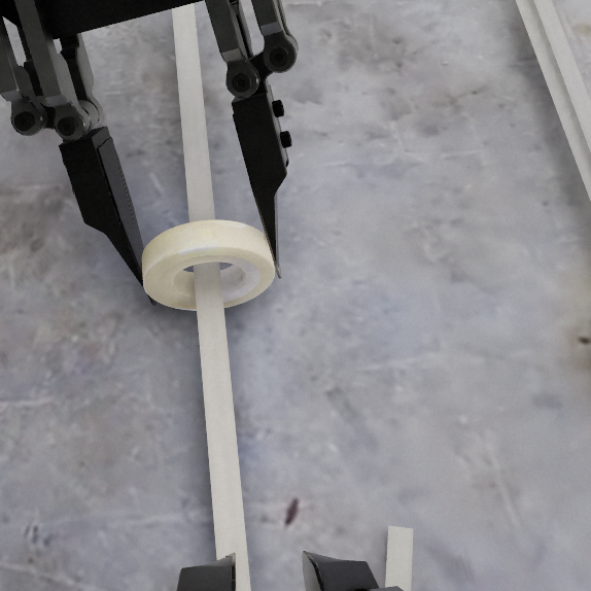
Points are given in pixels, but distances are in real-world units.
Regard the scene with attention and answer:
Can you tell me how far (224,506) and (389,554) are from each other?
51mm

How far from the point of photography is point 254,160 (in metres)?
0.263

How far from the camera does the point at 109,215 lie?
0.890ft

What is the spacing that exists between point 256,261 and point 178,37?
0.114m

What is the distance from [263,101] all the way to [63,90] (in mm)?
59

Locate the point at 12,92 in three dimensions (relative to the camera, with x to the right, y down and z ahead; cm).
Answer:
(-8.3, -6.0, 25.0)

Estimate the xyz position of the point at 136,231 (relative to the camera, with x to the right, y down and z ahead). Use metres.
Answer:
(-0.053, -0.021, 0.287)

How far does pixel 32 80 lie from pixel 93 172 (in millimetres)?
37

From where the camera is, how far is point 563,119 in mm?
330

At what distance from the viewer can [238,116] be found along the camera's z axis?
0.258 meters

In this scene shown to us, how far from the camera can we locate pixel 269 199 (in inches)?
10.59

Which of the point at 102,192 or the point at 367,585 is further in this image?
the point at 102,192

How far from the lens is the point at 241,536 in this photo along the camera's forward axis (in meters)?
0.258

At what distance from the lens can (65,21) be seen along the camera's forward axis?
0.813 feet

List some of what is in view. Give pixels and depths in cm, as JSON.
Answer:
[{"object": "white strip", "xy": [402, 542], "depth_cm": 26.5}, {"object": "tape roll", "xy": [169, 244], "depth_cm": 26.6}]

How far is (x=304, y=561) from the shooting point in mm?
218

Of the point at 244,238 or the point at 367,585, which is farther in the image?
the point at 244,238

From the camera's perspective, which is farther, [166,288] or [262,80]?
[166,288]
